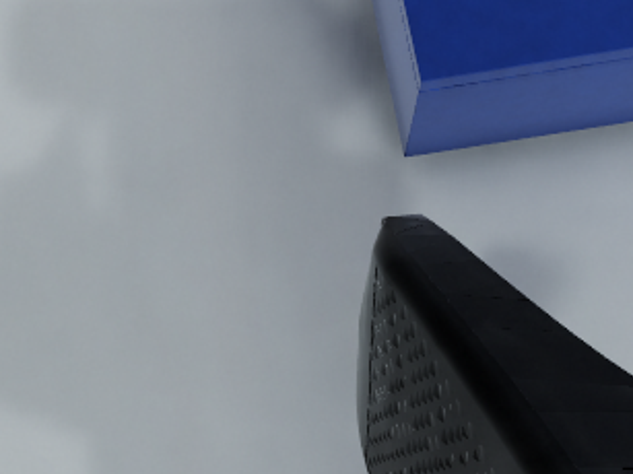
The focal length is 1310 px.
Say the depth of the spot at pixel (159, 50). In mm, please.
328 millimetres
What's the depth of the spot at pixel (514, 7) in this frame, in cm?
27.4 centimetres
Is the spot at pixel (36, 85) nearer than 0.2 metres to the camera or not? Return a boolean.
false
